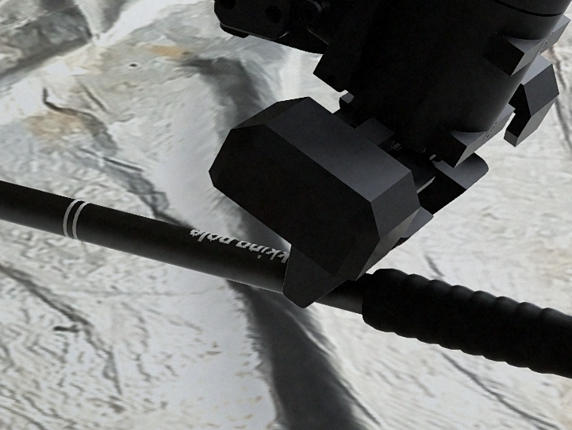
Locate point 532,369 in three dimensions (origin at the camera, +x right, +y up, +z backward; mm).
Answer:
(90, -57, -692)

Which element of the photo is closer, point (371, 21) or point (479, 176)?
point (371, 21)

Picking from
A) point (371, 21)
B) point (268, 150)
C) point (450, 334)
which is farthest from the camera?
point (450, 334)

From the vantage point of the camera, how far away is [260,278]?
28.93 inches

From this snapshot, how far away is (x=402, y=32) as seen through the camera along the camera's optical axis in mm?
650

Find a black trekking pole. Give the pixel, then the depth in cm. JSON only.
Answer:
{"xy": [477, 326], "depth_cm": 69.4}

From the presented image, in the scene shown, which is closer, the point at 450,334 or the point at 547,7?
the point at 547,7

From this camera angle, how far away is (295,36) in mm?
673

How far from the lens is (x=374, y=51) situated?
66.2 centimetres

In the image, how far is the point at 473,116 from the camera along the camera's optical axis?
659 mm

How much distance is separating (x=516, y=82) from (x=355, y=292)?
109mm

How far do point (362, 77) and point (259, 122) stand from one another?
61 millimetres

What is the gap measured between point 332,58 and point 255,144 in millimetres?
65

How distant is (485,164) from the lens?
0.730 meters

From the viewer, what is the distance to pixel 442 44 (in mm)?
642

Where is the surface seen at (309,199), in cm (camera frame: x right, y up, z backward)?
(0.8, 0.5, -60.9)

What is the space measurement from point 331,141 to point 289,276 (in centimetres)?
10.7

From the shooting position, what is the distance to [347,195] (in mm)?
607
